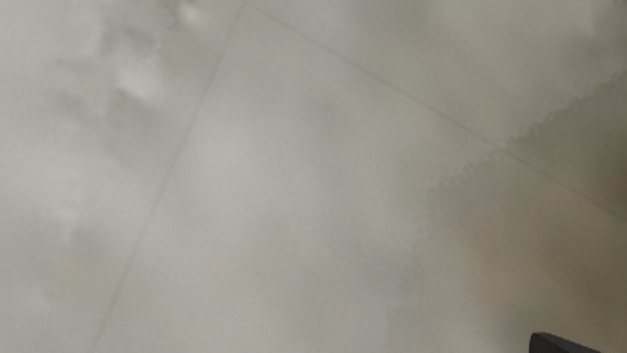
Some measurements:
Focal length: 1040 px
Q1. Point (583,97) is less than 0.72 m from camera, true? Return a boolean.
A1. false

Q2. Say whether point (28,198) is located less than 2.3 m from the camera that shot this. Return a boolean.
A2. true

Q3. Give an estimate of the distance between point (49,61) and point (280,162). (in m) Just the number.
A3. 0.255

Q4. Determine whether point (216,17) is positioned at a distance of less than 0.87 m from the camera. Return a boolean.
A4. false

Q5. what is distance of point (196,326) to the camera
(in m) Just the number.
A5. 0.969

